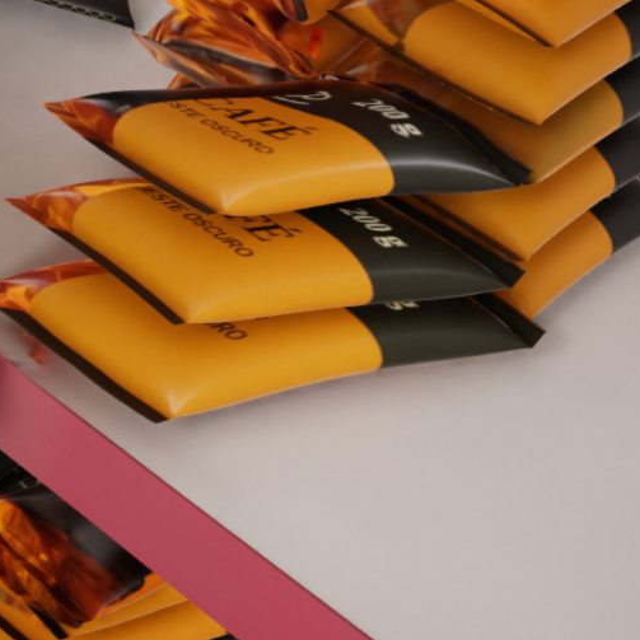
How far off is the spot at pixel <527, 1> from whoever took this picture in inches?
29.3
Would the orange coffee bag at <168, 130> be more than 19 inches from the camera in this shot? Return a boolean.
True
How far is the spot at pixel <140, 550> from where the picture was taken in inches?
30.7
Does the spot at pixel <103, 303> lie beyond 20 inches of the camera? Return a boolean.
True
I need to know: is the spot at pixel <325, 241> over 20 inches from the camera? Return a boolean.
True
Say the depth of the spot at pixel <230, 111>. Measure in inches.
31.3
